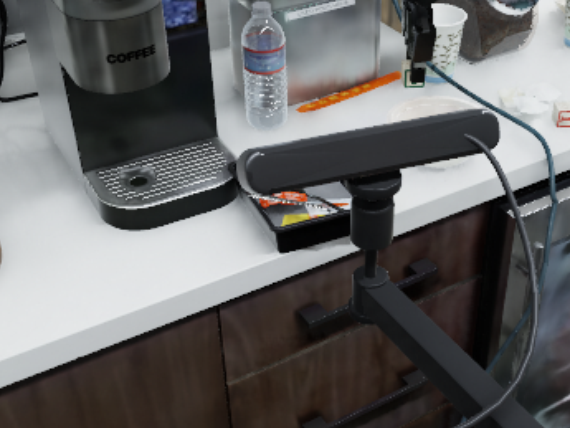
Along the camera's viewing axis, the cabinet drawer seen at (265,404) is 124.8 cm out.
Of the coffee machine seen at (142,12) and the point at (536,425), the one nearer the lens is the point at (536,425).
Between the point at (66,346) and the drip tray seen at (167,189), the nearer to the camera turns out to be the point at (66,346).
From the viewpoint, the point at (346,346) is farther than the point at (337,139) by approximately 72.9 cm.
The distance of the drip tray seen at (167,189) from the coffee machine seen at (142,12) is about 25.7 cm.
